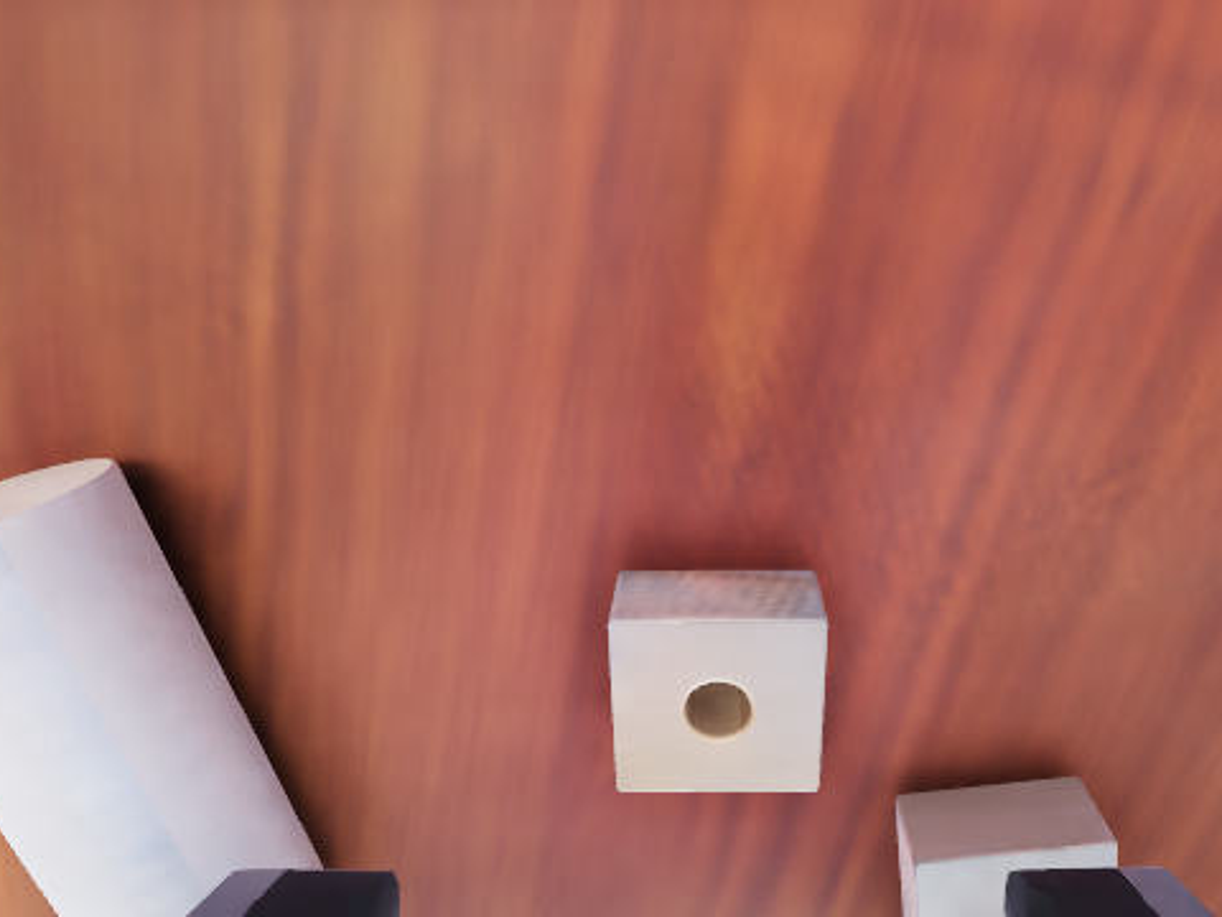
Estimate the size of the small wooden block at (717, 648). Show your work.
Actual span ≈ 3.2 cm
Opposite edges: (717, 570), (717, 792)
Span in the image = 792 - 570 = 222 px
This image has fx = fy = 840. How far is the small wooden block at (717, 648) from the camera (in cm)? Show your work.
Depth = focal length * actual span / span in the image = 840 * 3.2 / 222 = 12.1 cm
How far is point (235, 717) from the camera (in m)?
0.122
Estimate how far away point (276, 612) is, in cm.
12.8
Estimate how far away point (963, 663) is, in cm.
13.1
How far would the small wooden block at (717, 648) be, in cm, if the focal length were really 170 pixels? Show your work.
Depth = focal length * actual span / span in the image = 170 * 3.2 / 222 = 2.5 cm
